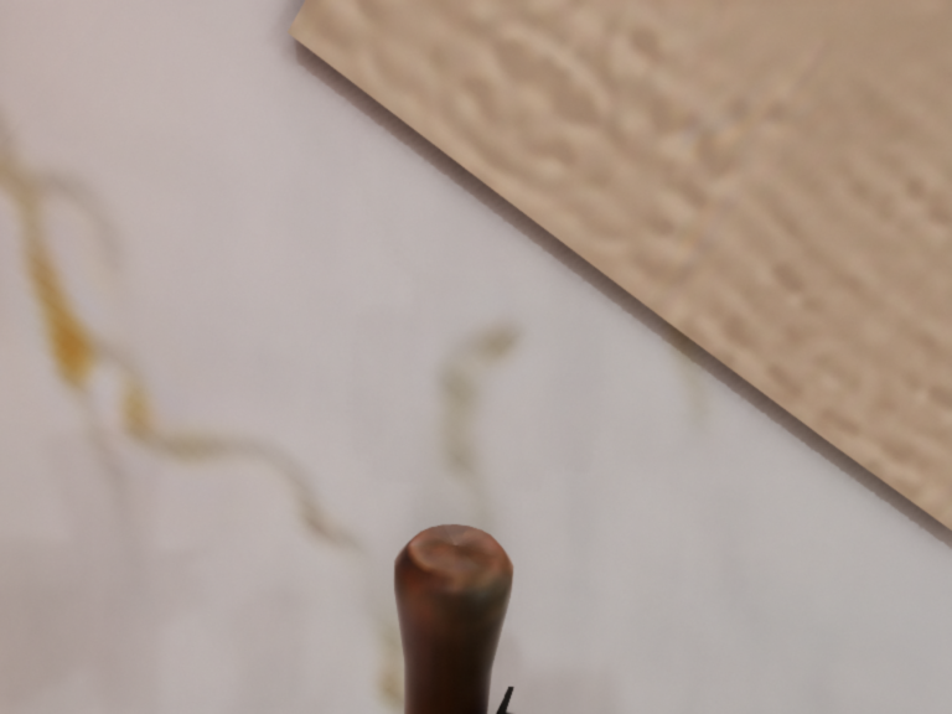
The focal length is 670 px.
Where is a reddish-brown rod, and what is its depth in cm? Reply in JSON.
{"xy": [472, 578], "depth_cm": 7.5}
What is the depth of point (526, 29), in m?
0.11
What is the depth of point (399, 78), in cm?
11.2
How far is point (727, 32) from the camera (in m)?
0.11
